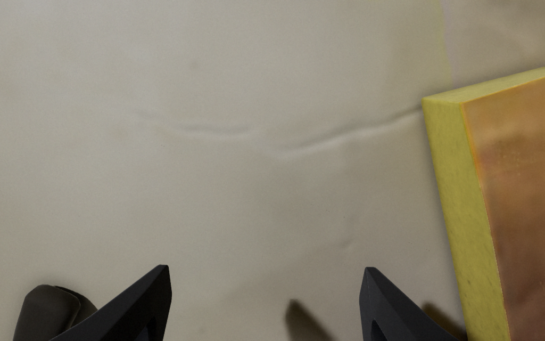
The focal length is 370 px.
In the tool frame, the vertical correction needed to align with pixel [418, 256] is 40 mm down.
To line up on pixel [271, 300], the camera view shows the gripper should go down.
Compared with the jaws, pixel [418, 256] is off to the right.
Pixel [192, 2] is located 122 mm from the end effector's fingertips.
